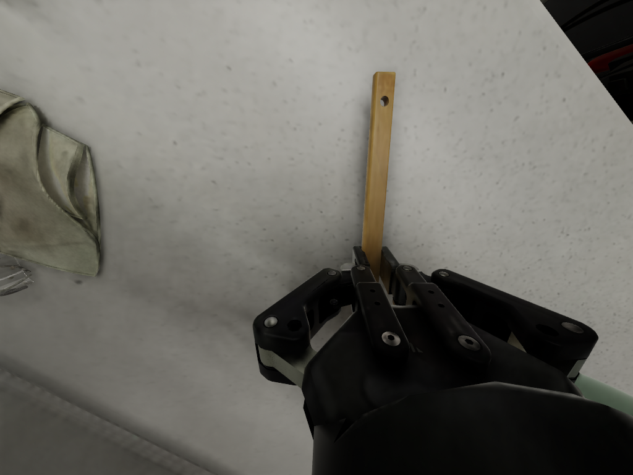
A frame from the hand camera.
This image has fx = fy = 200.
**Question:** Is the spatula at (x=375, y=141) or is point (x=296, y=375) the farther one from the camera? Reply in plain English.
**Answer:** From the camera's viewpoint, the farther of the spatula at (x=375, y=141) and point (x=296, y=375) is the spatula at (x=375, y=141).

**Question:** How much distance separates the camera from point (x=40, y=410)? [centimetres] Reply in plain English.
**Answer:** From where the picture was taken, point (x=40, y=410) is about 26 centimetres away.

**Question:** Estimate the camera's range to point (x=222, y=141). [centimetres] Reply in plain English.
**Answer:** The distance between the lens and point (x=222, y=141) is 16 centimetres.

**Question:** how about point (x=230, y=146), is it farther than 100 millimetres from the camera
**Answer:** yes

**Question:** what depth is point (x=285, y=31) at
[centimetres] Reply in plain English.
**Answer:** In this image, the depth of point (x=285, y=31) is roughly 14 centimetres.

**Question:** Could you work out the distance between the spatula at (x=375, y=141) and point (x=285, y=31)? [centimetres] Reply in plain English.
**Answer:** Point (x=285, y=31) lies at a distance from the spatula at (x=375, y=141) of about 10 centimetres.

